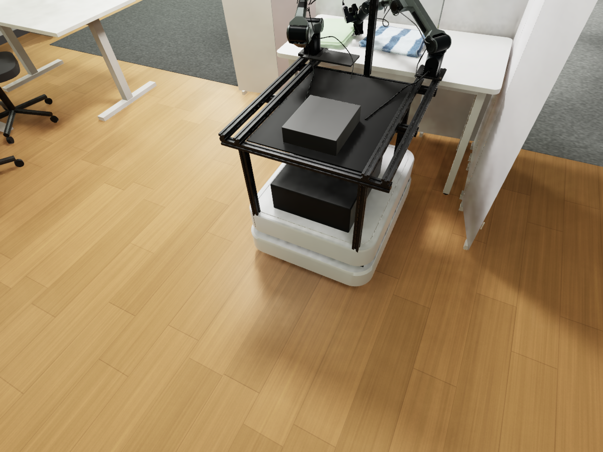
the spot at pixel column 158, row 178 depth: 2.49 metres
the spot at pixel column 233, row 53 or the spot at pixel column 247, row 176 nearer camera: The spot at pixel column 247, row 176
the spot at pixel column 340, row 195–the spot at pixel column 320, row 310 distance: 0.60 metres
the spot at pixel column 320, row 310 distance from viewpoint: 1.78 metres
